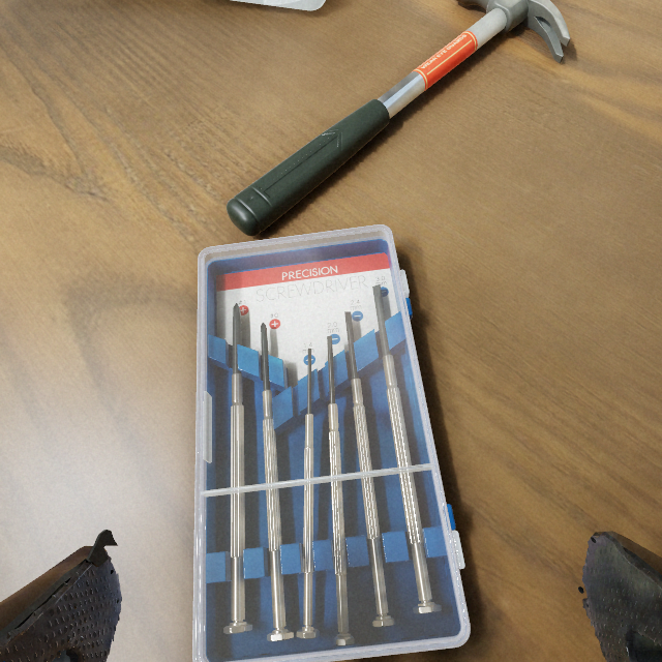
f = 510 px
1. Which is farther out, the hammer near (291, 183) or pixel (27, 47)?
pixel (27, 47)
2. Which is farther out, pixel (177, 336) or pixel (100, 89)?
pixel (100, 89)
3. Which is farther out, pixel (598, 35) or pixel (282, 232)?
pixel (598, 35)
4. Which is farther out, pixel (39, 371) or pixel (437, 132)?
pixel (437, 132)
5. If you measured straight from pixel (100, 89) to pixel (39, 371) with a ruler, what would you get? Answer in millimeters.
approx. 151 mm
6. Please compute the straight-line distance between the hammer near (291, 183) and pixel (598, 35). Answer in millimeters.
approx. 170 mm
